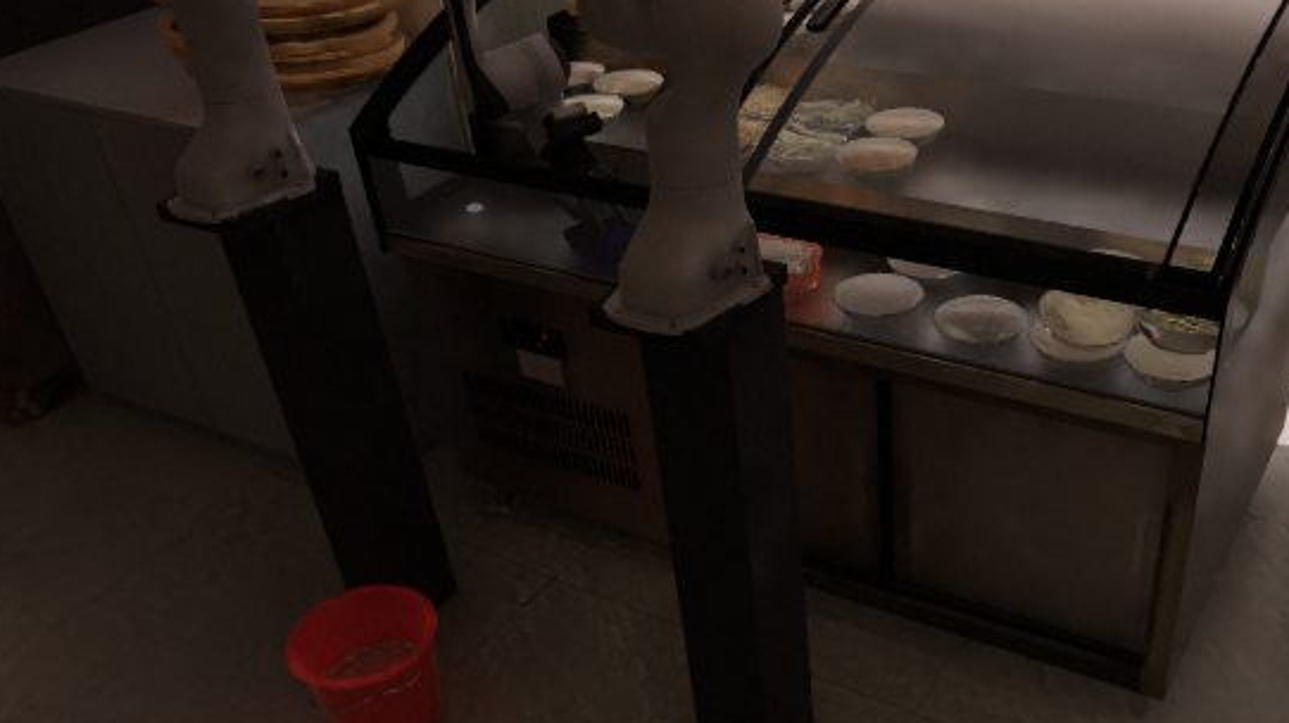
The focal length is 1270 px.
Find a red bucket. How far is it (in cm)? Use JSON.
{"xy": [381, 633], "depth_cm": 225.5}
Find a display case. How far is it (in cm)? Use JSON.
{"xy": [1237, 391], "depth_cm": 189.5}
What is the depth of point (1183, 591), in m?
1.928
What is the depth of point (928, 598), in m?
2.225
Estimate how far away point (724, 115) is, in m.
1.467
